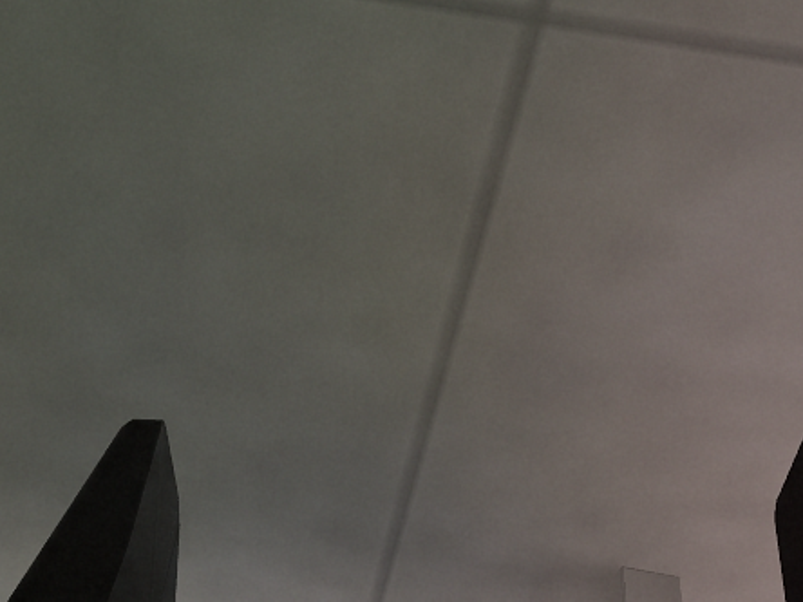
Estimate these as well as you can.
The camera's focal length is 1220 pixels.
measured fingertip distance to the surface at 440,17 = 40.5 centimeters
